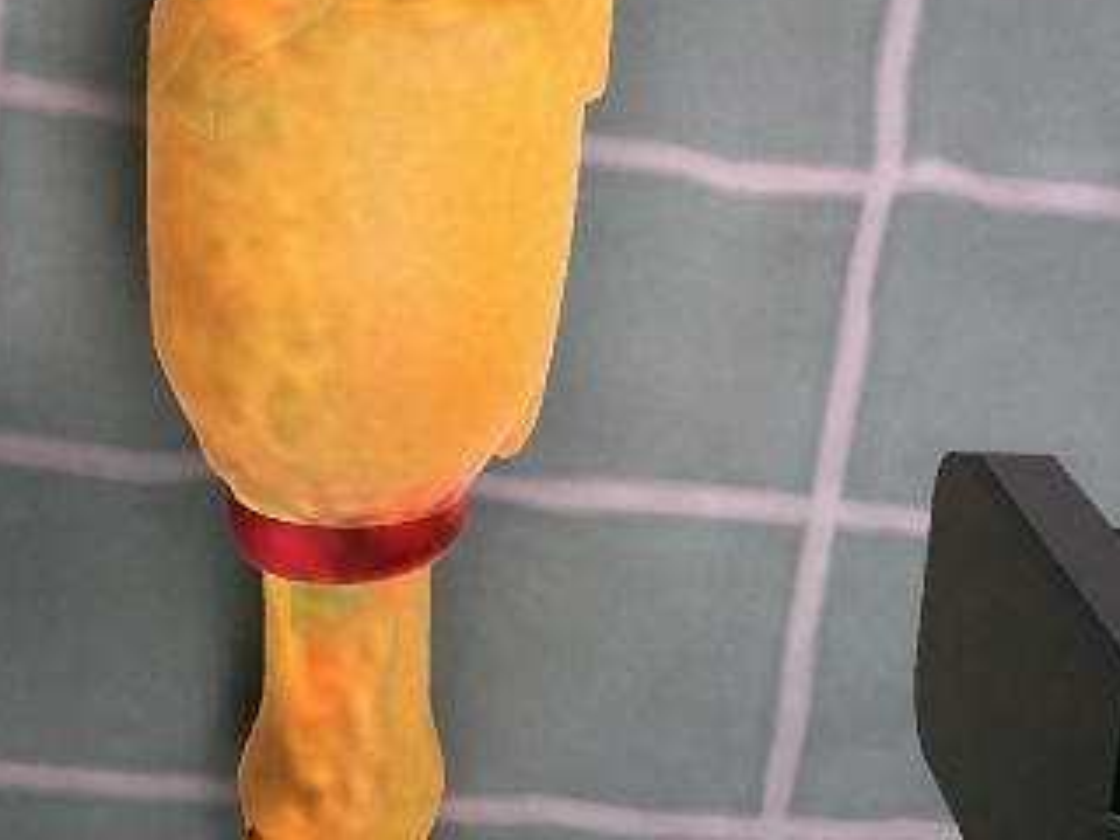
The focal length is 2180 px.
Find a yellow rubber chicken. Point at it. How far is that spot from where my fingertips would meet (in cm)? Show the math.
Where the fingertips would meet: at (386, 559), depth ≈ 14.8 cm
Yellow rubber chicken: at (355, 393), depth ≈ 20.5 cm
Forward = object depth - fingertip depth = 20.5 - 14.8 = 5.7 cm
Right of the fingertips ≈ -0.7 cm
Down from the fingertips ≈ -0.5 cm
Distance = √(forward² + right² + down²) = √(5.7² + (-0.7)² + (-0.5)²) = 5.8 cm
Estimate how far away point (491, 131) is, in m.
0.20
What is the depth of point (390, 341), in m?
0.20
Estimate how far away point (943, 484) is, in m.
0.15
